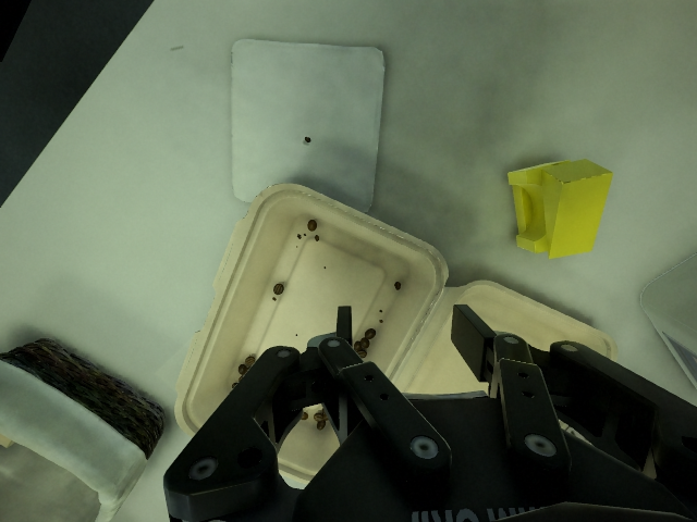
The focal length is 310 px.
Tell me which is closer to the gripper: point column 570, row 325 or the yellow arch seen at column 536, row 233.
the yellow arch seen at column 536, row 233
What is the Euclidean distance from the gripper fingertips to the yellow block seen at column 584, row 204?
approx. 14.2 centimeters
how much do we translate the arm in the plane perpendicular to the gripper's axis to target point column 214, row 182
left by 14.3 centimeters, up by 7.2 centimeters
